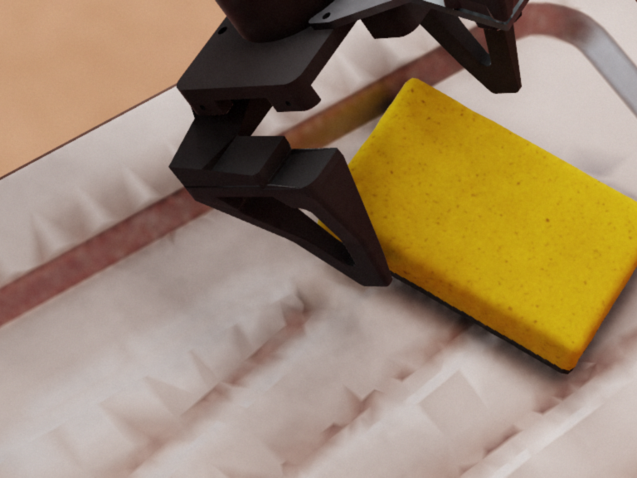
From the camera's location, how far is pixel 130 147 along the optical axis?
107.4 cm

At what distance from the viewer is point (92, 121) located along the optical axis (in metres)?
2.041

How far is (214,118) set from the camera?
1.019 m

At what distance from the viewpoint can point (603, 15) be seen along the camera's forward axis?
113.0cm

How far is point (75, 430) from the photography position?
102.2 cm

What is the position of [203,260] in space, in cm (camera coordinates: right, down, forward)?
(-4.3, 0.8, 106.5)

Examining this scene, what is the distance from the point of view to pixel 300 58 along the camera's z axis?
981 millimetres

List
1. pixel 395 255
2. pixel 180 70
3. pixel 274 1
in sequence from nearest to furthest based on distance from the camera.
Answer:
pixel 274 1 < pixel 395 255 < pixel 180 70

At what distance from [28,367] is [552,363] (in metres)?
0.194

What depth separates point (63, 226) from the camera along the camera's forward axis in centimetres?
105.4

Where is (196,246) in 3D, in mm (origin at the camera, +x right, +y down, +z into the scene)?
(-46, 3, 1067)

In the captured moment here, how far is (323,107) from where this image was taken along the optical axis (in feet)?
3.586

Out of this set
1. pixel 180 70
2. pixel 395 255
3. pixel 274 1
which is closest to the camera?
pixel 274 1

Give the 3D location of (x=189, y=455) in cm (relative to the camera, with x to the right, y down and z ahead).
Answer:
(-4.7, 7.8, 102.3)

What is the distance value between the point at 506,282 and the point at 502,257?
1.1 centimetres

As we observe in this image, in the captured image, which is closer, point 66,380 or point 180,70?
point 66,380

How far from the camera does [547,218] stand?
106.4cm

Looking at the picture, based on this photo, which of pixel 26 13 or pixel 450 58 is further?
pixel 26 13

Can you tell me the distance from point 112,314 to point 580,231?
0.178 meters

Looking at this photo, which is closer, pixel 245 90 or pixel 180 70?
pixel 245 90

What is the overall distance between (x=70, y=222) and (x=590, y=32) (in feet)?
0.747

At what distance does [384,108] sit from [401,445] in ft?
0.476
